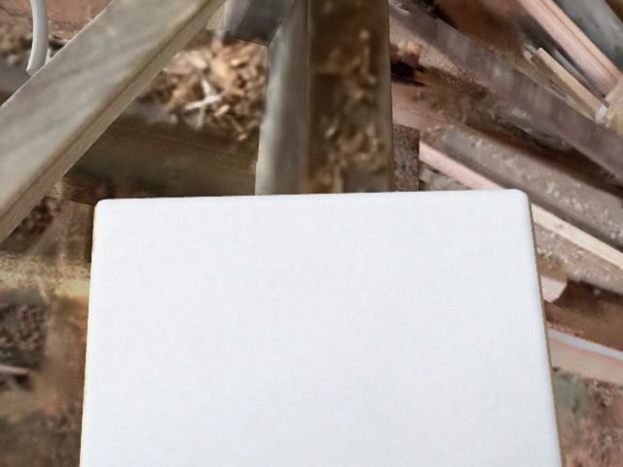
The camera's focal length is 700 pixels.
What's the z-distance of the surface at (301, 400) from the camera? ~0.073 m
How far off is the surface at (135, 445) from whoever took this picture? ~0.073 m
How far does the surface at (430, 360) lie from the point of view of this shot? ~0.074 m
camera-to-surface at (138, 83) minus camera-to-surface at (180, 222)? ~0.188 m
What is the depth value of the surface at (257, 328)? ~0.076 m
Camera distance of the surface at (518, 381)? ~0.072 m
